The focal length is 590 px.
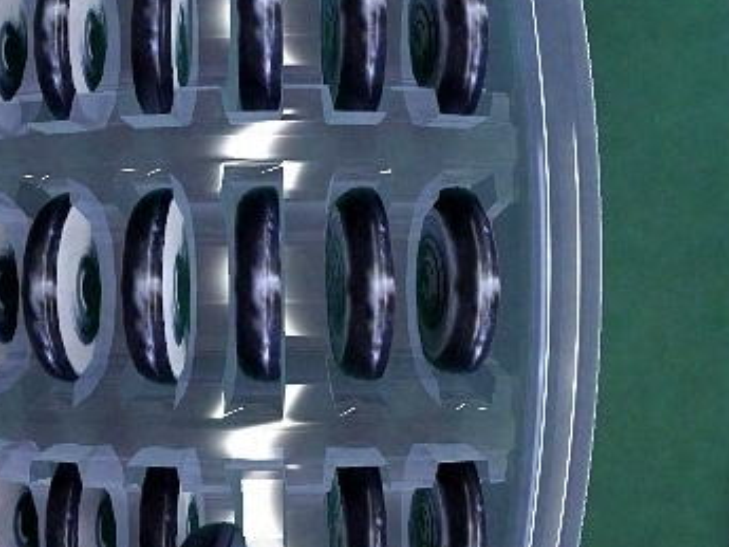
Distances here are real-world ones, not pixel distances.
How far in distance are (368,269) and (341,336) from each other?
20 mm

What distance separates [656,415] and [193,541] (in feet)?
0.446

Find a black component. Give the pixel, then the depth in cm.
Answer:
[254, 1], 9.7 cm

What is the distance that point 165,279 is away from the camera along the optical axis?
0.101m

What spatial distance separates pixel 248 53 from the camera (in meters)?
0.102

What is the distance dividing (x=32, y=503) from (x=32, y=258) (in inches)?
2.52

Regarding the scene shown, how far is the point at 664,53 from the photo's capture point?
6.07 inches

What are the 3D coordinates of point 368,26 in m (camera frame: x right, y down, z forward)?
(0.002, -0.045, 0.102)

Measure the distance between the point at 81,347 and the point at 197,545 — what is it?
55 mm

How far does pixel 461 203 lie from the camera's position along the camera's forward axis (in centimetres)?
11.3

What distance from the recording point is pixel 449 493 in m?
0.112

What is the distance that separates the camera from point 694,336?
15.6 centimetres

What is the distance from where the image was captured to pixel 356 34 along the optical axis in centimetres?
10.3

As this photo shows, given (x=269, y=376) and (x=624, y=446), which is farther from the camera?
(x=624, y=446)

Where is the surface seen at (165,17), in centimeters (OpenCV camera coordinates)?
(-3.5, -4.7, 9.6)

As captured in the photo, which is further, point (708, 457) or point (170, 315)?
point (708, 457)

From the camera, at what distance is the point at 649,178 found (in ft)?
0.503

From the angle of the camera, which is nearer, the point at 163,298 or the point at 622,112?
the point at 163,298
